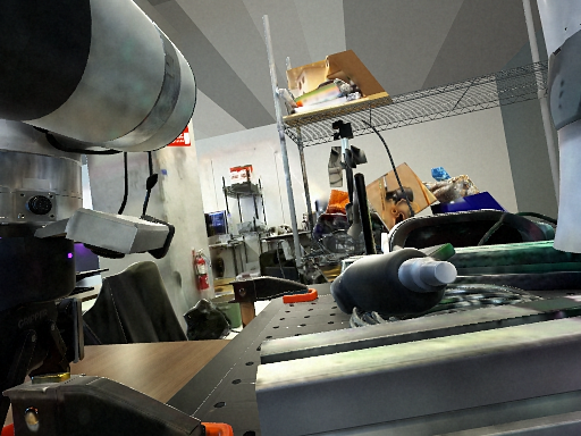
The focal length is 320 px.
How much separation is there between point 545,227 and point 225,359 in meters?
0.352

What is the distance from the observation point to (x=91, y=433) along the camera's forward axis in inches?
5.34

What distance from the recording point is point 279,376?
98 millimetres

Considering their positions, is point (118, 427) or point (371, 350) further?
point (118, 427)

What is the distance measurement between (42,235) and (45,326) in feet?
0.261

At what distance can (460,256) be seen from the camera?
325mm

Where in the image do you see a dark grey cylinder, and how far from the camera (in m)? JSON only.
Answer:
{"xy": [363, 284], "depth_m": 0.255}

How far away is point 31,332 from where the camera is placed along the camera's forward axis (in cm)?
22.8

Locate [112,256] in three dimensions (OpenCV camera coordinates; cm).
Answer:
(-11.8, 2.5, 21.6)

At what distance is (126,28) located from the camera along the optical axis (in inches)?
6.70

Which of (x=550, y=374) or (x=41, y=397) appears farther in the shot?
(x=41, y=397)

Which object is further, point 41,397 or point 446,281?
point 446,281

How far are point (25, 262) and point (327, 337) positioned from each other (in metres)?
0.213

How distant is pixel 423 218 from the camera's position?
42.6 cm

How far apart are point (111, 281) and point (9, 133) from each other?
3.640 feet

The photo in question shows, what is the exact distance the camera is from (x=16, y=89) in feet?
0.446

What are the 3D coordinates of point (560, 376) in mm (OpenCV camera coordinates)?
(80, 47, 96)

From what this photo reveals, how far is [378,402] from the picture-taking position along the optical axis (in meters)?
0.094
